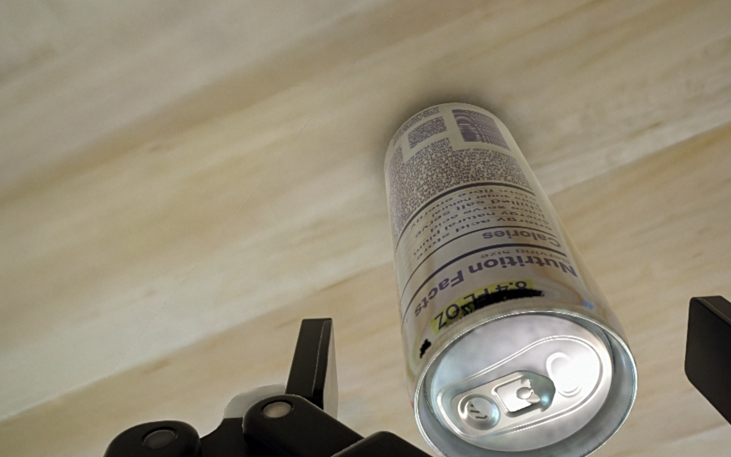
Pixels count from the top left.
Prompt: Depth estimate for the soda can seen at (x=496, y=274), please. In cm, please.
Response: 14.6cm

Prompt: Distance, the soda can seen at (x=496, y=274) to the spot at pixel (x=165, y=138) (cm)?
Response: 16.3cm

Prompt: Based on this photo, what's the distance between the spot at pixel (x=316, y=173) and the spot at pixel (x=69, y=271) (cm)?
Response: 11.8cm

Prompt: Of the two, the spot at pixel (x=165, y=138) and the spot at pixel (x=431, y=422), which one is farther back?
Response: the spot at pixel (x=165, y=138)

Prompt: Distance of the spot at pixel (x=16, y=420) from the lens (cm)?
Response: 33.0cm

